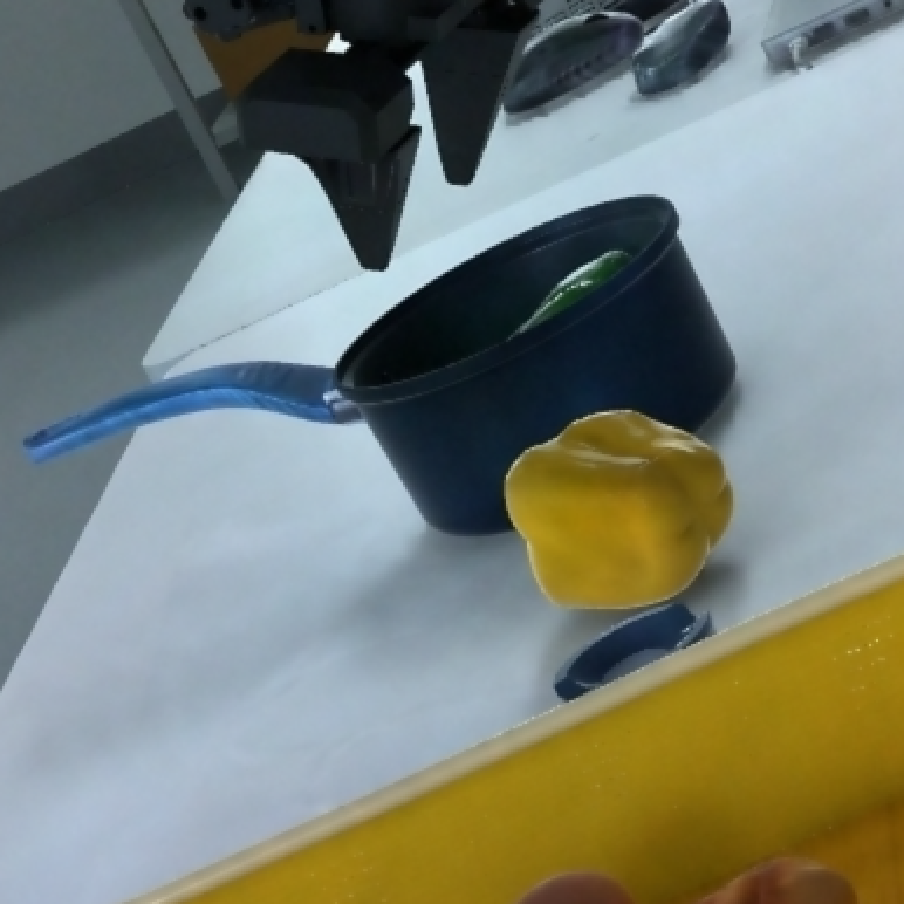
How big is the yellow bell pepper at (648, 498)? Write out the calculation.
Real span ≈ 9.0 cm
Edges: (527, 548), (724, 468)
Span in pixels = √((724 − 527)² + (548 − 468)²) = 213 px
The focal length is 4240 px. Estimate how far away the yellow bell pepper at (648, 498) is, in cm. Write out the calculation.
Distance from the camera = focal length × real span ÷ span in pixels = 4240 × 9.0 ÷ 213 = 179.2 cm
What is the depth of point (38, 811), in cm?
184.7
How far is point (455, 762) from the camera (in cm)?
143.1
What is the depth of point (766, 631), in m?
1.41
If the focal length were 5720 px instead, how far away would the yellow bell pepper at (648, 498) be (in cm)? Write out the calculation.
Distance from the camera = focal length × real span ÷ span in pixels = 5720 × 9.0 ÷ 213 = 241.7 cm
